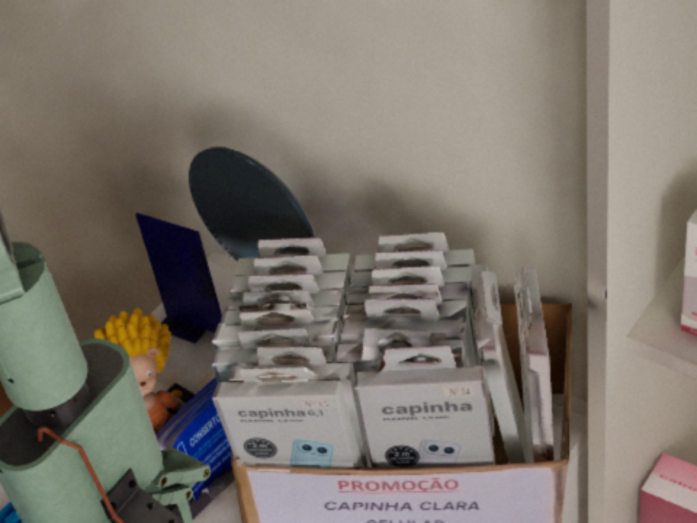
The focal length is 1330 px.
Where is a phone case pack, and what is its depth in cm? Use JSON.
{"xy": [263, 436], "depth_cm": 93.0}
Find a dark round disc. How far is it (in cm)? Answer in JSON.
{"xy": [243, 217], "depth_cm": 106.5}
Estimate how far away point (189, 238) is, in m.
1.13
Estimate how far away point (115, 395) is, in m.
0.75
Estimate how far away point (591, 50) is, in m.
0.78
